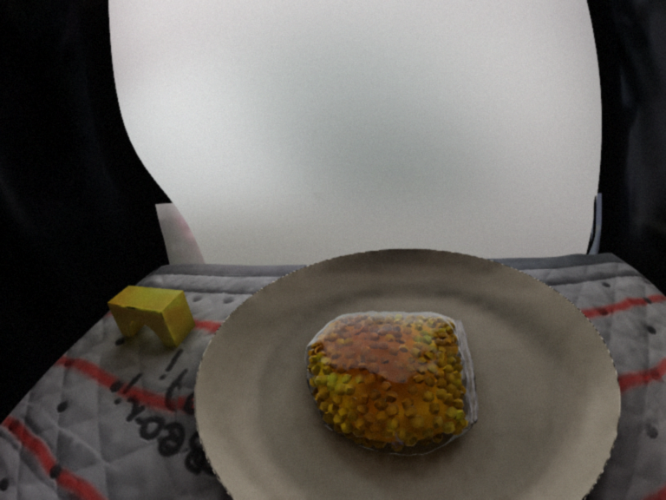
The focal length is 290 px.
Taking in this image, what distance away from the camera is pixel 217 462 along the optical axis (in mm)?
77

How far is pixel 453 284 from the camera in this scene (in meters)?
0.200

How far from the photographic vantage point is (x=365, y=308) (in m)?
0.193

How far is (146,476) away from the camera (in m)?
0.083

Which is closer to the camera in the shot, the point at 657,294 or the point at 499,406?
the point at 499,406

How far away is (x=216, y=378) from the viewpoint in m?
0.122

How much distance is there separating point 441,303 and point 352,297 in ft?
0.205

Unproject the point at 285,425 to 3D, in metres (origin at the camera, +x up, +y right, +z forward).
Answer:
(-0.077, -0.021, 0.113)

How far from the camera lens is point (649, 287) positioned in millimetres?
155

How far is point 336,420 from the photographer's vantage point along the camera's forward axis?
105mm

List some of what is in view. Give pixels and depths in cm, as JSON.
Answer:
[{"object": "yellow block", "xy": [170, 327], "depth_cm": 16.2}]

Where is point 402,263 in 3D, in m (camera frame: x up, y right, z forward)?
(-0.010, 0.052, 0.216)

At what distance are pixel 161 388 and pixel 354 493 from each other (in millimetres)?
117

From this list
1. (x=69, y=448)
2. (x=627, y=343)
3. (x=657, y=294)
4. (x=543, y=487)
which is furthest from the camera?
(x=657, y=294)

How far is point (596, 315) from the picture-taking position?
148 millimetres

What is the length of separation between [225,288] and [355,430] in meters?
0.174

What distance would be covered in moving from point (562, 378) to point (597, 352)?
0.073 ft

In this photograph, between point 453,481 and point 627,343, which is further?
point 627,343
